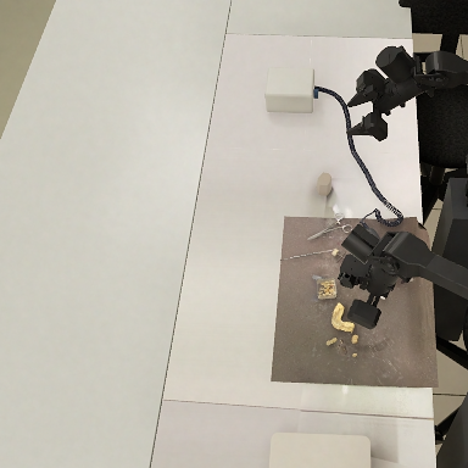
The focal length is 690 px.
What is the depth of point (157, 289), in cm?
171.6
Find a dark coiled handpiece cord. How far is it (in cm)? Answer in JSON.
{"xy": [374, 189], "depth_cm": 186.9}
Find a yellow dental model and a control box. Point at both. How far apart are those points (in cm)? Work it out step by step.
Yellow dental model: pixel (336, 315), depth ≈ 164.9 cm
Control box: pixel (296, 87), depth ≈ 200.7 cm
Offset across the image ≈ 62.9 cm
Depth offset = 200.7 - 164.9 = 35.8 cm
Distance = sqrt(offset across the image^2 + depth offset^2) = sqrt(62.9^2 + 35.8^2) = 72.4 cm
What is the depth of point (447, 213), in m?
1.92
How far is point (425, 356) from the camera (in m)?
1.61
